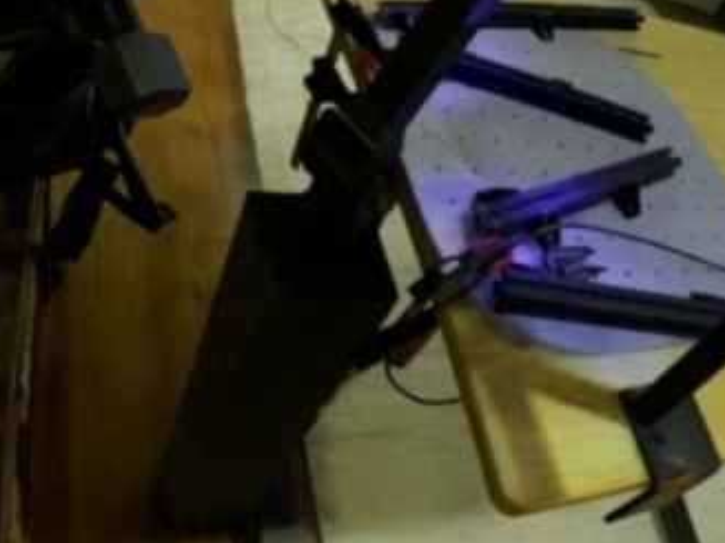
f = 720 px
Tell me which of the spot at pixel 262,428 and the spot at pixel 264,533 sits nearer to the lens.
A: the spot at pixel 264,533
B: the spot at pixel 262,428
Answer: B
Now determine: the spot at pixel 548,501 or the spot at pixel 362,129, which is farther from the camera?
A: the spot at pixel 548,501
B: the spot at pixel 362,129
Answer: B
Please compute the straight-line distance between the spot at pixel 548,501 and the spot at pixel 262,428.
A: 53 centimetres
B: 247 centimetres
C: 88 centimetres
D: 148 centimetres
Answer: A
